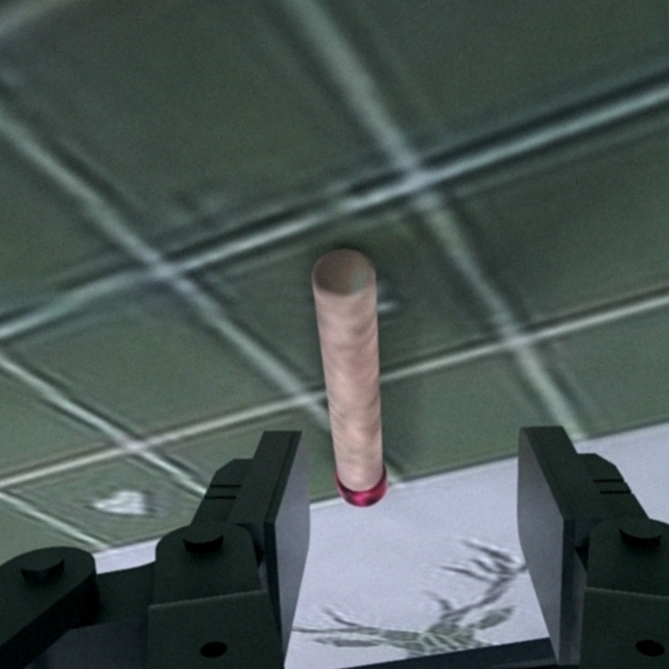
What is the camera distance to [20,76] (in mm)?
122

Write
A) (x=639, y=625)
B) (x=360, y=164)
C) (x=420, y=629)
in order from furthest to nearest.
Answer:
(x=420, y=629) → (x=360, y=164) → (x=639, y=625)

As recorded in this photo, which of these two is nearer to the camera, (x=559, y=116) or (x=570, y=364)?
(x=559, y=116)

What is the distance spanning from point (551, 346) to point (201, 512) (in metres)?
0.080

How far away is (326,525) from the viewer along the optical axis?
0.249 m

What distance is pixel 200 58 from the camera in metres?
0.119

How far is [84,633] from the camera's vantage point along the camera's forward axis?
0.104 meters

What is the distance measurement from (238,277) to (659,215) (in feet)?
0.235

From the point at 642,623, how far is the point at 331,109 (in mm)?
79

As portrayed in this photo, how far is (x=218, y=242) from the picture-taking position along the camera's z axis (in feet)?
0.491

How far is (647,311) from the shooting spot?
0.166 metres

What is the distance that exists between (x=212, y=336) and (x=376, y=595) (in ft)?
0.518

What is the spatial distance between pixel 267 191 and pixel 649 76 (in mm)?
58

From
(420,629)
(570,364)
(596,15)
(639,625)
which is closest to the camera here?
(639,625)

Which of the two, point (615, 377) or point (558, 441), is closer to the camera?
point (558, 441)

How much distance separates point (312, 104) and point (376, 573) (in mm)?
190

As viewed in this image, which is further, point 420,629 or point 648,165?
point 420,629

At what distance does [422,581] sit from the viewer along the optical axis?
287mm

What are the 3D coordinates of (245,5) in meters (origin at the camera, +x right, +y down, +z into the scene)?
(-0.011, -0.041, 0.113)

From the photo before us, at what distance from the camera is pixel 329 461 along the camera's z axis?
0.216 meters

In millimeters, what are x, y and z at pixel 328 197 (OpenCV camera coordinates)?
(-1, -22, 141)

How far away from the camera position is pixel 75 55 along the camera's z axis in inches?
4.68

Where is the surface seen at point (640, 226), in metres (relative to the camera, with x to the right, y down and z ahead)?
(0.051, -0.018, 0.147)
